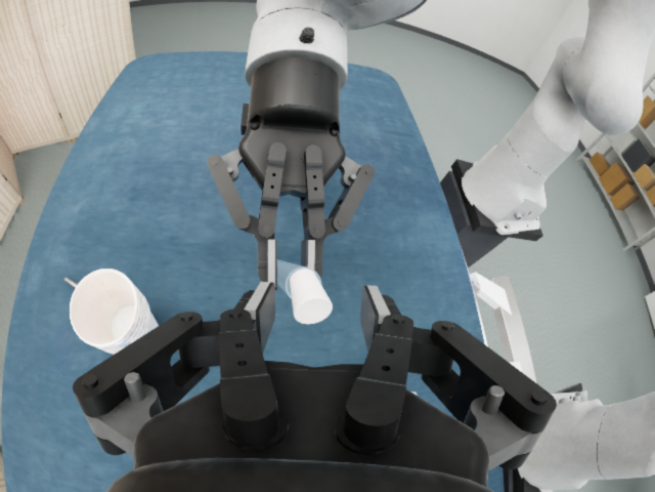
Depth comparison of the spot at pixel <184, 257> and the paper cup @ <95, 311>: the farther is the spot at pixel <184, 257>.
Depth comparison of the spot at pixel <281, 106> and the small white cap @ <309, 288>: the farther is the spot at pixel <281, 106>.
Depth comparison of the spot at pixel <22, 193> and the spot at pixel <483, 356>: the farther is the spot at pixel <22, 193>.
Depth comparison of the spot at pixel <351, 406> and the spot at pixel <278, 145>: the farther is the spot at pixel <278, 145>.
